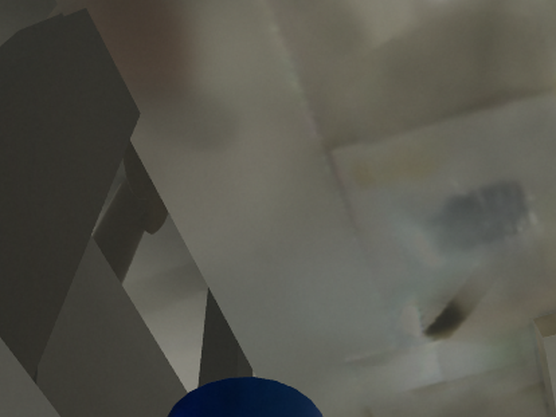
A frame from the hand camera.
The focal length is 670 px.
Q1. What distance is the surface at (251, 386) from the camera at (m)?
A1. 0.099 meters

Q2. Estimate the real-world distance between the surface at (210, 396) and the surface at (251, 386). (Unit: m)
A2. 0.006 meters

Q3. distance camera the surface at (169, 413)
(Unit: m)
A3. 0.103 meters

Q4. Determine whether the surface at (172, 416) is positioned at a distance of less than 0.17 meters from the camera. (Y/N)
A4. Y

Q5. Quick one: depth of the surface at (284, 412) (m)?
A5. 0.096 meters

